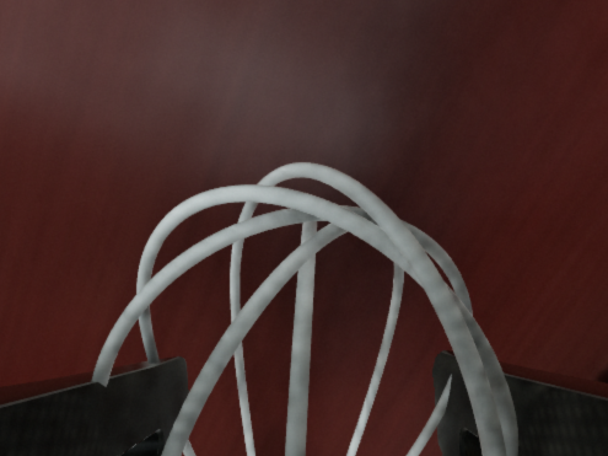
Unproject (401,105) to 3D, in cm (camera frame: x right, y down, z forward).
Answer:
(2.5, -3.1, 10.9)

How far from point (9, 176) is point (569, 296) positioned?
16.3cm

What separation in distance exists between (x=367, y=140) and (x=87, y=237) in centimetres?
8.1

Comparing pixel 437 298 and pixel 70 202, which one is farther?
pixel 70 202

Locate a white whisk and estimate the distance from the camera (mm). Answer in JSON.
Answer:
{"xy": [399, 232], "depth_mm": 35}

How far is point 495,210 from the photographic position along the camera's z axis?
120 mm

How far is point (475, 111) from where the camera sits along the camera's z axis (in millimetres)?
110

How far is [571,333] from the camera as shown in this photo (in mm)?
136

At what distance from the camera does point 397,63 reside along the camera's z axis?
10.5cm

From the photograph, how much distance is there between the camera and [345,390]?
14.0 cm

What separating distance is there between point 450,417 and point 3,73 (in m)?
0.122

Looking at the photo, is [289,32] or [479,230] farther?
[479,230]

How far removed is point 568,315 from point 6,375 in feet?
0.576

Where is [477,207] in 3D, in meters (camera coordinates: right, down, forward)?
(0.049, -0.006, 0.120)

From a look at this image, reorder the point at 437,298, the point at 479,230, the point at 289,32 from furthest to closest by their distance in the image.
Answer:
the point at 479,230
the point at 289,32
the point at 437,298

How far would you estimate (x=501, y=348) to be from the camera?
13.7cm

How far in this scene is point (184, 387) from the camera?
7.7 cm

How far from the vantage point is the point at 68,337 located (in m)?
0.129
